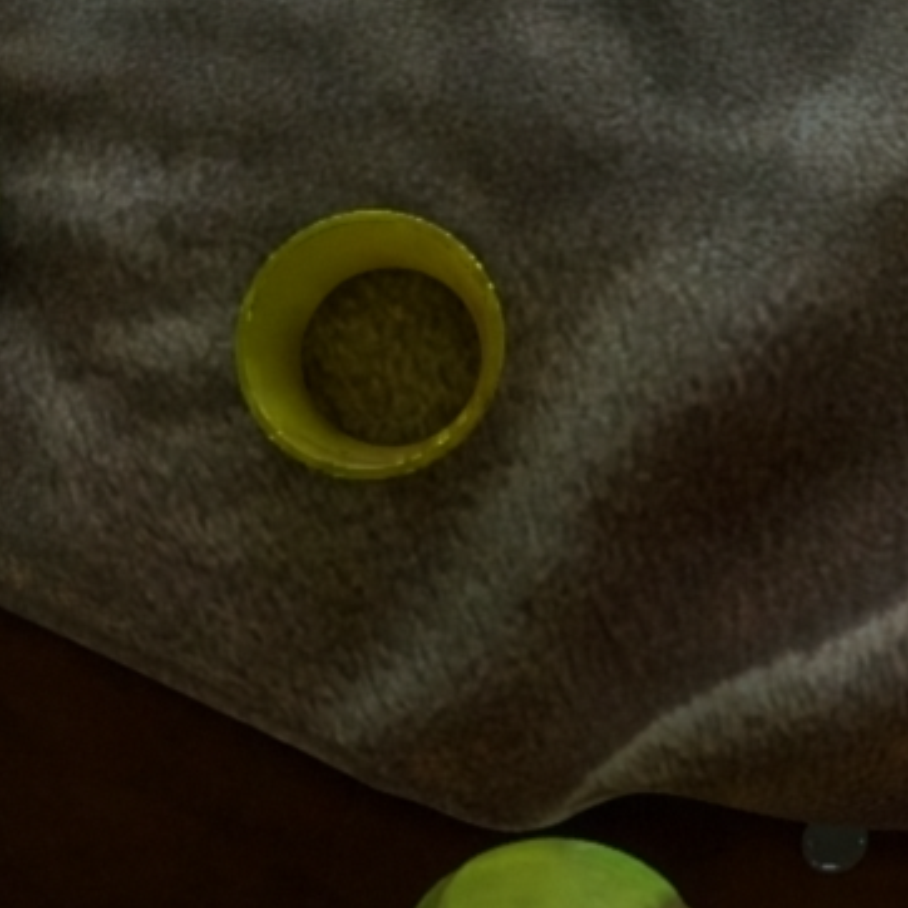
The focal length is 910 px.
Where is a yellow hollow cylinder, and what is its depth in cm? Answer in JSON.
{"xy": [297, 417], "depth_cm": 20.9}
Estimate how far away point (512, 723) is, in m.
0.21
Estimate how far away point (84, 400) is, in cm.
22.1
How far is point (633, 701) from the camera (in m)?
0.20
